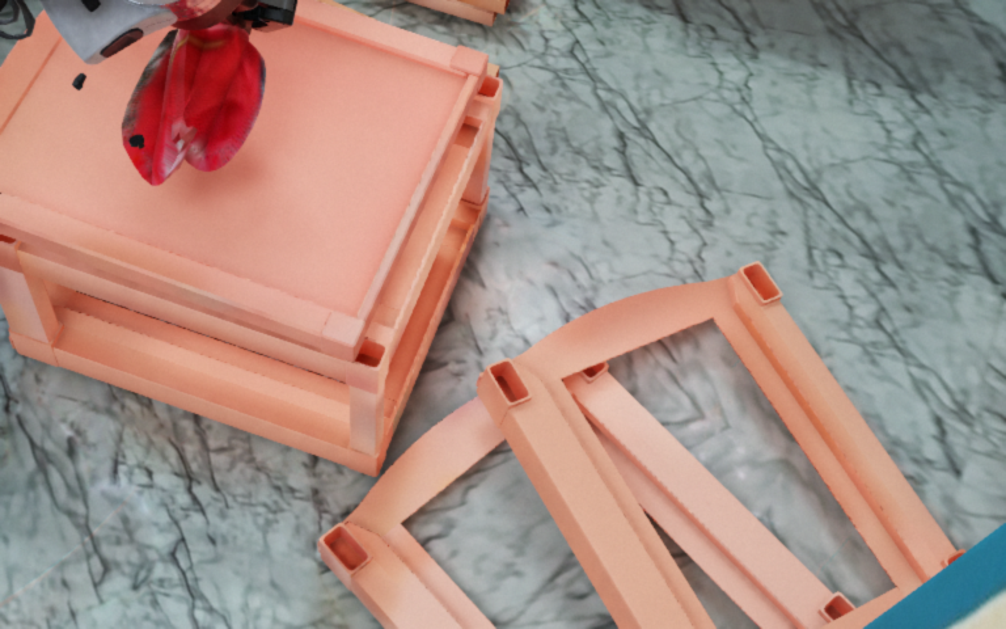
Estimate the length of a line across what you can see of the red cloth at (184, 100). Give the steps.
Real size ≈ 8.8 cm
Edges: (140, 78), (250, 133)
Size in the image = √((250 - 140)² + (133 - 78)²) = 123 px
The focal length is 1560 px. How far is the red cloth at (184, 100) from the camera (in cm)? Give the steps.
Depth = focal length × real size / size in the image = 1560 × 8.8 / 123 = 111.6 cm
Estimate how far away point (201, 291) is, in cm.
114.6
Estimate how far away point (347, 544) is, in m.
1.280
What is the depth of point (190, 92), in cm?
111.6
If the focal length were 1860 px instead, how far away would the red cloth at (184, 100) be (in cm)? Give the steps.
Depth = focal length × real size / size in the image = 1860 × 8.8 / 123 = 133.1 cm
